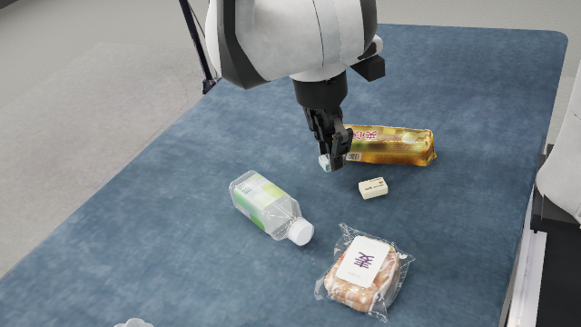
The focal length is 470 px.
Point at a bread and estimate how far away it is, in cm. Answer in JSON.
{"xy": [362, 281], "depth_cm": 57.6}
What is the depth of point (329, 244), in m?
0.68
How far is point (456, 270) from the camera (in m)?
0.62
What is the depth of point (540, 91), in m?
0.89
